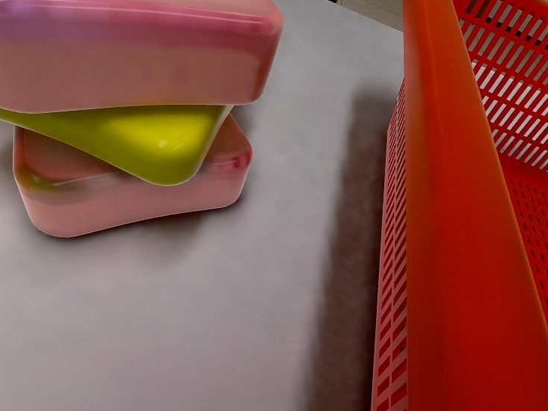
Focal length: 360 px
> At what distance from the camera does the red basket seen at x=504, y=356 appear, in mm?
45 mm.
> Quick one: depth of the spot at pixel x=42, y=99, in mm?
101 mm.
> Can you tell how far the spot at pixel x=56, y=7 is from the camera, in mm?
87 mm.
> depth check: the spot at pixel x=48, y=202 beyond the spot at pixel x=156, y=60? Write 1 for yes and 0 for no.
1
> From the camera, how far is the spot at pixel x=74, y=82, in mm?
101 mm.
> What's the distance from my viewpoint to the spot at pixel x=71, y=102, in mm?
105 mm.
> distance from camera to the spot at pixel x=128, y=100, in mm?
113 mm.
